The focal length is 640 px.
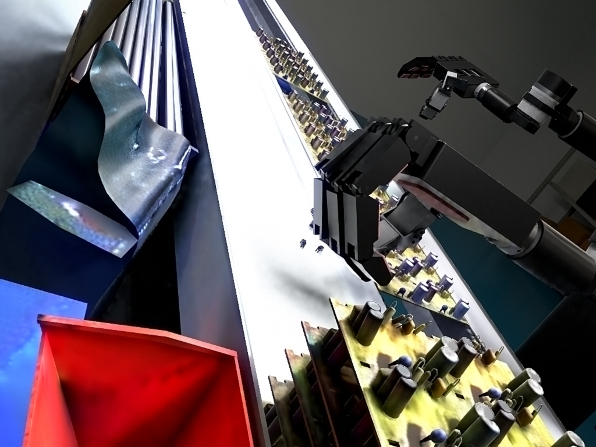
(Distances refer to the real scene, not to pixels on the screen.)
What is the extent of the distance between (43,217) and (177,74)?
0.35 meters

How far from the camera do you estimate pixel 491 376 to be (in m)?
0.41

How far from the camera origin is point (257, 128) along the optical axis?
954 mm

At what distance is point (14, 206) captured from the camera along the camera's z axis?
0.56 meters

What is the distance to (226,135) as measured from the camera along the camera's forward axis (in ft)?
2.81

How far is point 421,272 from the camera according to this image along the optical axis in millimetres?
850

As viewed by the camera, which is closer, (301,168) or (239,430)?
(239,430)

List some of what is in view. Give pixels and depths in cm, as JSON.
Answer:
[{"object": "yellow circuit board panel", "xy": [429, 295], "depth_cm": 77.2}]

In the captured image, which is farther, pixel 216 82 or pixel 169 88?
pixel 216 82

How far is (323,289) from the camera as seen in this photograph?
0.65 metres

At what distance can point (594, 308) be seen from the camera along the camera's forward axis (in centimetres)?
108.6

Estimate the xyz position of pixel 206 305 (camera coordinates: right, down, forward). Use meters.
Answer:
(-0.070, 0.063, 0.491)

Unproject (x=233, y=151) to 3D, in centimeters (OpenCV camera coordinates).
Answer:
(-8.3, -9.3, 82.6)

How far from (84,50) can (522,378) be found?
0.45 m

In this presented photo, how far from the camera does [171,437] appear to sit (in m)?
0.43

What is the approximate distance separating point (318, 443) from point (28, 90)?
803mm

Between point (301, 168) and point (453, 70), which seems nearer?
point (301, 168)

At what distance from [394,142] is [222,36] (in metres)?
0.88
